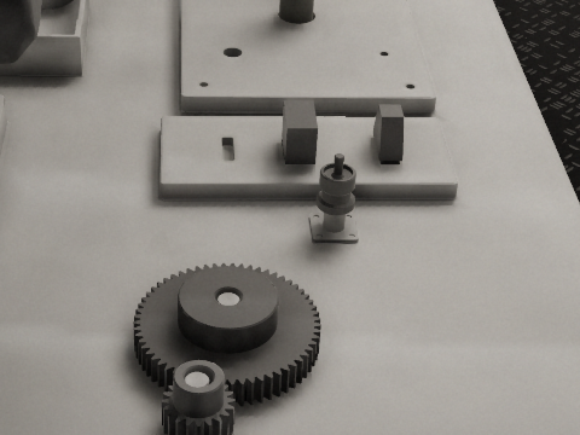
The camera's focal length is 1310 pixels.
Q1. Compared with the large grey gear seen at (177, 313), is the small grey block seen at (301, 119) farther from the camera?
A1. Yes

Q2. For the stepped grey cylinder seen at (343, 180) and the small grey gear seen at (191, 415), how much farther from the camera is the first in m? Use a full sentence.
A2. Measured from the camera, the stepped grey cylinder seen at (343, 180) sits behind the small grey gear seen at (191, 415) by 0.081 meters.

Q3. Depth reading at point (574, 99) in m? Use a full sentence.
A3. The distance between the lens and point (574, 99) is 0.601 meters.

